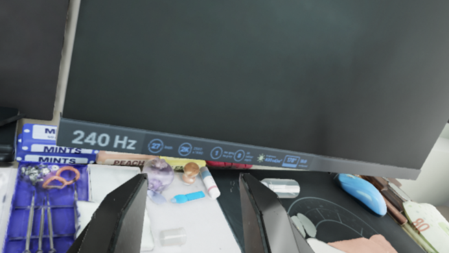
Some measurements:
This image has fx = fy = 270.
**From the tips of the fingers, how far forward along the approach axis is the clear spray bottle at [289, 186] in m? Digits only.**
0.255

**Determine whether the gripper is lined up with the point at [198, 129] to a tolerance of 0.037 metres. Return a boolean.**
False

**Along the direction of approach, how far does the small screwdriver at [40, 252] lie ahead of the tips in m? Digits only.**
0.065

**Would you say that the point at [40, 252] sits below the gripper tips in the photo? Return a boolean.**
True

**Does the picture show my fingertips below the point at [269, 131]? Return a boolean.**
True

